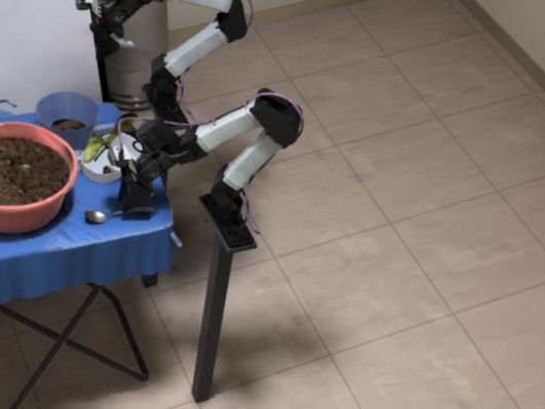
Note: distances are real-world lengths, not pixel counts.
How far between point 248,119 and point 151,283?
121.2cm

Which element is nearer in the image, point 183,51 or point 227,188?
point 227,188

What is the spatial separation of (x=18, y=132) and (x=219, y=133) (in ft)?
1.840

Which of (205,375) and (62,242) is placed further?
(205,375)

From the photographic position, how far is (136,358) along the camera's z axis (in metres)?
3.286

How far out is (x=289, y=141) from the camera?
245.1cm

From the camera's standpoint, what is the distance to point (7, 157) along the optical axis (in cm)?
265.2

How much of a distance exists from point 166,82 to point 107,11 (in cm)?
26.1

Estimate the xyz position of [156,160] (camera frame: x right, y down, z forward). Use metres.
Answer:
(-0.286, -0.110, 2.577)

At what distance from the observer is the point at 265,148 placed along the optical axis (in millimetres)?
2499

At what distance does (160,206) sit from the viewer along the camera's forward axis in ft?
8.919

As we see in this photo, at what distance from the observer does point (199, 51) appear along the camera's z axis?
113.57 inches

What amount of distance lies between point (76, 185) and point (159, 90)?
409mm

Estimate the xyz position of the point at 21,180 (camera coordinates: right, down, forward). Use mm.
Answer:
(-627, -60, 2600)

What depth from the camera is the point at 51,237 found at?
2.578m

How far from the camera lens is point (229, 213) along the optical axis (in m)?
2.648

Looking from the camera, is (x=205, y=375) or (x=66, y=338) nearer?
(x=66, y=338)
